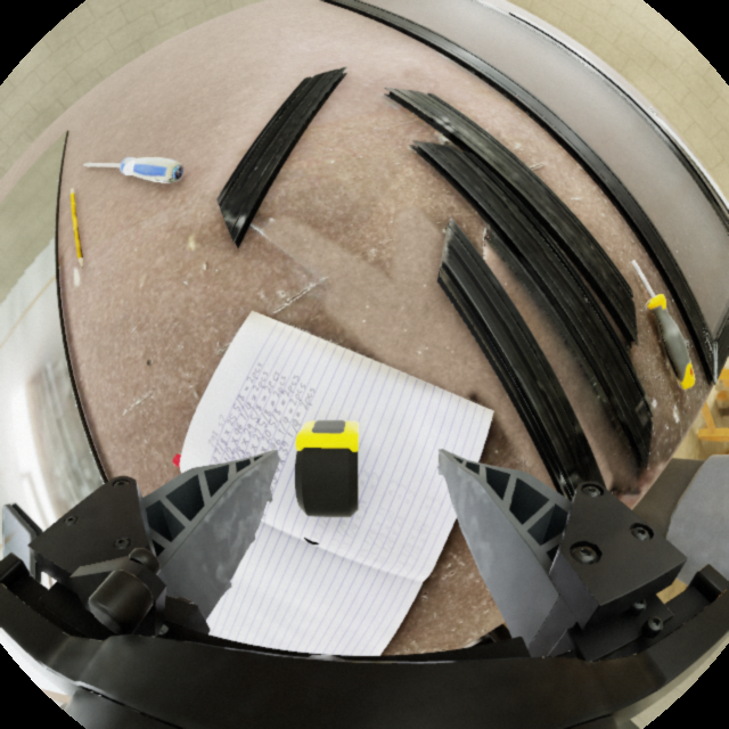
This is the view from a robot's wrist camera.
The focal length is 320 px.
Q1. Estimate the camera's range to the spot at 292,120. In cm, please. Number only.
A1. 27.2

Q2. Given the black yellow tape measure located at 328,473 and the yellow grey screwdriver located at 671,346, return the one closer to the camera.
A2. black yellow tape measure

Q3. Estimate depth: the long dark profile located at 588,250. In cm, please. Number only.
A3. 25.0

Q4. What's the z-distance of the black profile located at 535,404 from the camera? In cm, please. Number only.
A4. 22.7

